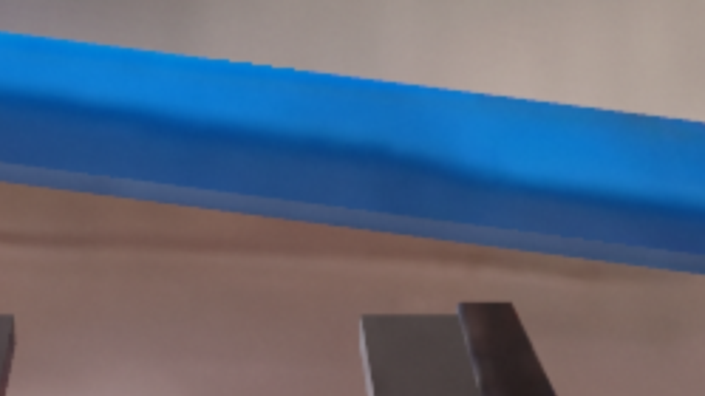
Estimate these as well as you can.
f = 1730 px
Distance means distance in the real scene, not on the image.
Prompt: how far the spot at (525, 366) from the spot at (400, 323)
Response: 1.1 cm

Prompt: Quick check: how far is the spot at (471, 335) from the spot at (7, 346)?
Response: 3.5 cm

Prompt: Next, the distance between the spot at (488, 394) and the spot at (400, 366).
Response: 0.8 cm

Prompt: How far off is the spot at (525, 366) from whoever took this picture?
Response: 12.6 cm

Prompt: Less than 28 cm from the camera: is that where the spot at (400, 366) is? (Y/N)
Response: Y

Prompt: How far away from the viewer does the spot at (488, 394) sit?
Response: 12.3 cm

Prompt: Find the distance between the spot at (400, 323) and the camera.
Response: 13.3 cm

